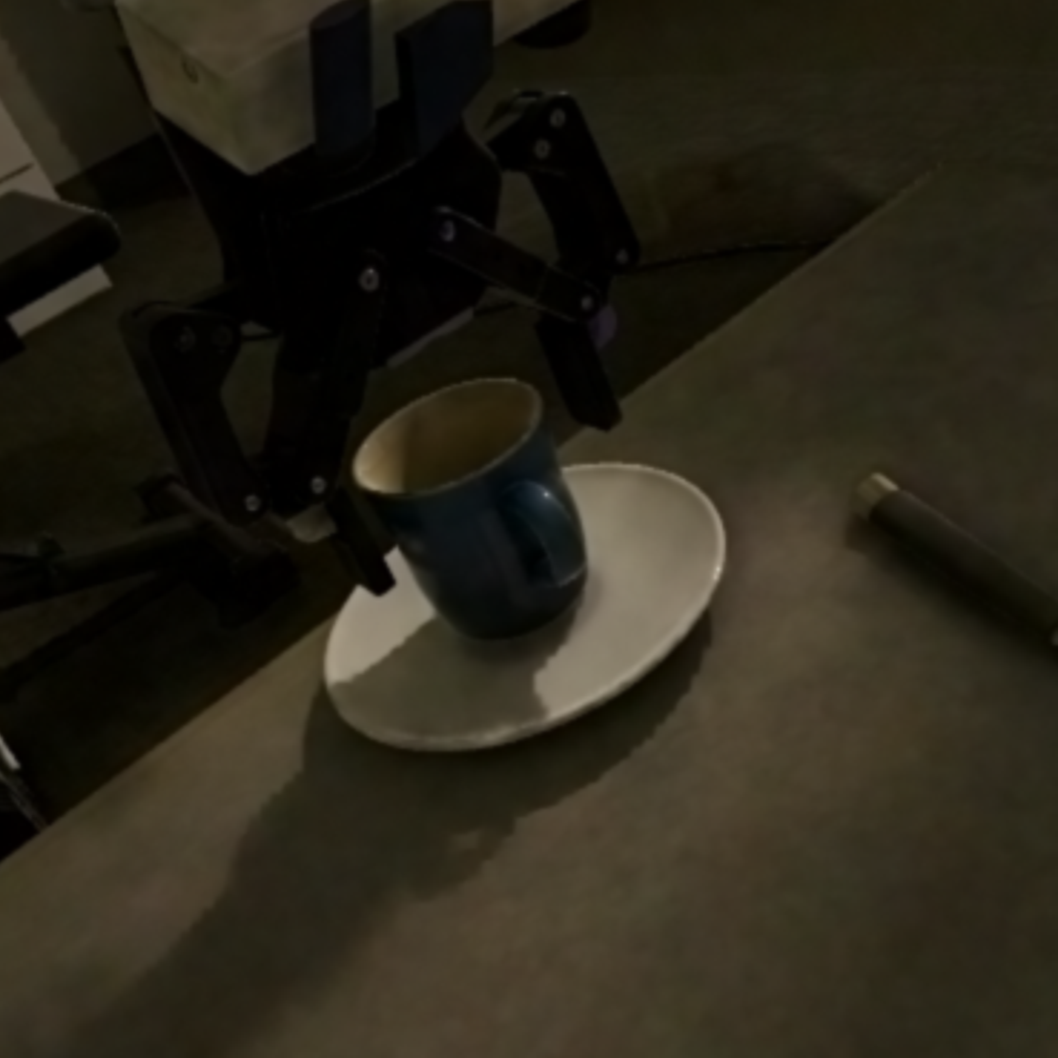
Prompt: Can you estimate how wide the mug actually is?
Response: The mug is roughly 0.056 m across.

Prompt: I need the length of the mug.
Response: Physically, the mug is about 0.086 m in length.

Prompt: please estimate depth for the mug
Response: The z-distance from the camera to the mug is 0.372 m.

